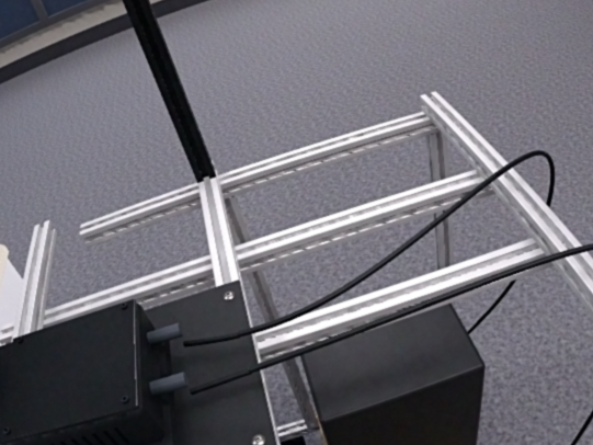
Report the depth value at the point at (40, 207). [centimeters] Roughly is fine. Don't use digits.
One hundred eighty-four centimetres
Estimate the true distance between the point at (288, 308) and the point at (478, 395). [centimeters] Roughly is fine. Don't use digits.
Sixty-three centimetres
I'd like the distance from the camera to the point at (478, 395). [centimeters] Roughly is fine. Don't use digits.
Sixty-five centimetres
